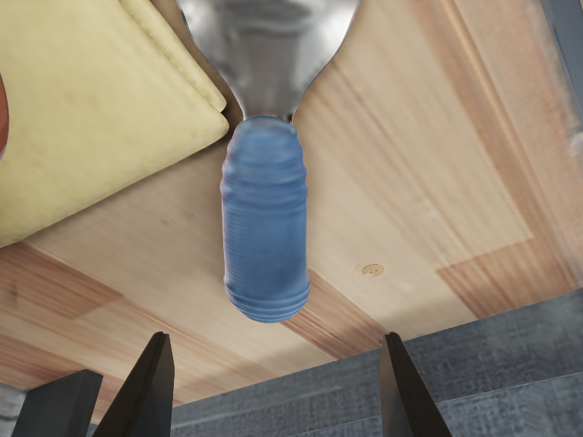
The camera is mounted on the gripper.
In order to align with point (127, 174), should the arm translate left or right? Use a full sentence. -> With respect to the fingers, point (127, 174) is located on the left.
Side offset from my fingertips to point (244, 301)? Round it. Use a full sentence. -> In the left-right direction, point (244, 301) is displaced from the claw by 1 centimeter left.
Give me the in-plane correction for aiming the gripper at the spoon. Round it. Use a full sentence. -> The planar move that aligns the end effector with the spoon is 0 centimeters left and 6 centimeters up.
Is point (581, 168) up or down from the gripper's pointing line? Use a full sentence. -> In the gripper's frame, pointing straight at point (581, 168) requires the gripper to move up.
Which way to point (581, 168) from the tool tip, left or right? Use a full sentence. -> With respect to the fingers, point (581, 168) is located on the right.
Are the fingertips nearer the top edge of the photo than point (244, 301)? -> No.
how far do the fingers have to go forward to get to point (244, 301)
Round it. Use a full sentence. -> The approach depth from the fingertips to point (244, 301) is about 3 centimeters.
